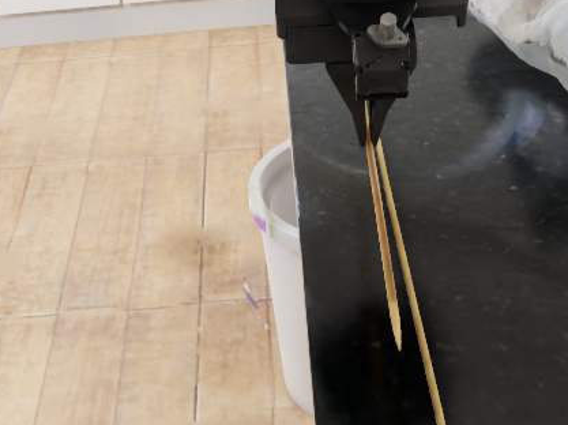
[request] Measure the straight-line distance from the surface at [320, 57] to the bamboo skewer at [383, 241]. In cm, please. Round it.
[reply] 11 cm
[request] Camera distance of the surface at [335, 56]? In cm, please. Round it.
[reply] 54 cm
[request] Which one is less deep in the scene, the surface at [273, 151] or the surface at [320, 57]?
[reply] The surface at [320, 57]
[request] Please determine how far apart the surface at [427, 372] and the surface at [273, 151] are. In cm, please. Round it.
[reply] 110 cm
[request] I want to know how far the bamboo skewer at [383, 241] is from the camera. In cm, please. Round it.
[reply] 52 cm
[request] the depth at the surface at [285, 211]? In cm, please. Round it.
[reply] 165 cm
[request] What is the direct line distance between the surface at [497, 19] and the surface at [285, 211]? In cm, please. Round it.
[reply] 89 cm
